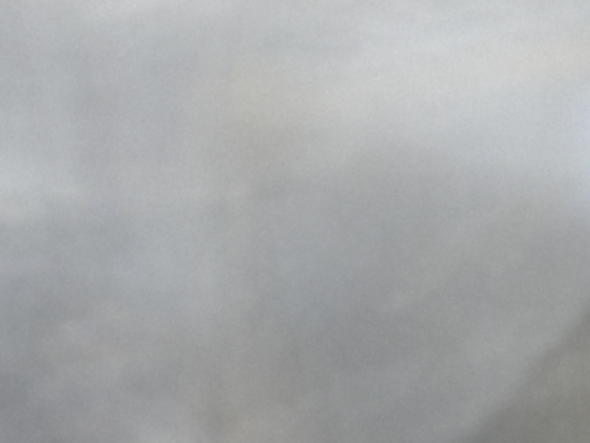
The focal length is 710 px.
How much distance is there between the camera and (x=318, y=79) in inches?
5.15

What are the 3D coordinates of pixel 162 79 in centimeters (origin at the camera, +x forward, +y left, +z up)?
(11.7, 2.3, 2.4)

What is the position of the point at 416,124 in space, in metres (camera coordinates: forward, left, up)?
(0.140, -0.021, 0.019)

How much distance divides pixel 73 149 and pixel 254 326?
0.043 meters

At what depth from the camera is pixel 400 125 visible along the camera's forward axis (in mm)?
139

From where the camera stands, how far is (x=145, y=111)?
0.116m

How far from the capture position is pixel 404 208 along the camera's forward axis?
139 millimetres

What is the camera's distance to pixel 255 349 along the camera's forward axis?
4.88 inches

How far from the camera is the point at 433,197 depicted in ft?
0.465

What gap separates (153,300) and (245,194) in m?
0.024

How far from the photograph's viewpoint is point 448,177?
14.4 cm

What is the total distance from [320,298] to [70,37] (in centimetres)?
6.2

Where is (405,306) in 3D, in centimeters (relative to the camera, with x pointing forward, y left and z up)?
(13.8, -1.9, -1.6)

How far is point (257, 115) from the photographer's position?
125 millimetres

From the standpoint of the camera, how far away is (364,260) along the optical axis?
0.441ft

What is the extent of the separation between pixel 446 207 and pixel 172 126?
0.056m
